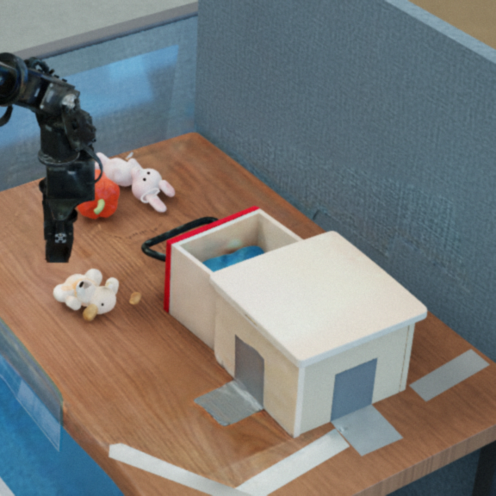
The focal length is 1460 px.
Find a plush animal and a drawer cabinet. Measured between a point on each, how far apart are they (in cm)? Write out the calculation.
Plush animal: pixel (151, 183), depth ≈ 166.6 cm
Drawer cabinet: pixel (320, 306), depth ≈ 135.2 cm
Difference in the image plane ≈ 20.5 cm
Depth difference = 166.6 - 135.2 = 31.4 cm
Total distance = √(difference in the image plane² + depth difference²) = √(20.5² + 31.4²) = 37.5 cm
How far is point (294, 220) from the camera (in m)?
1.653
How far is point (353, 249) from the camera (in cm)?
142.9
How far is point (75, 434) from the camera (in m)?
1.372
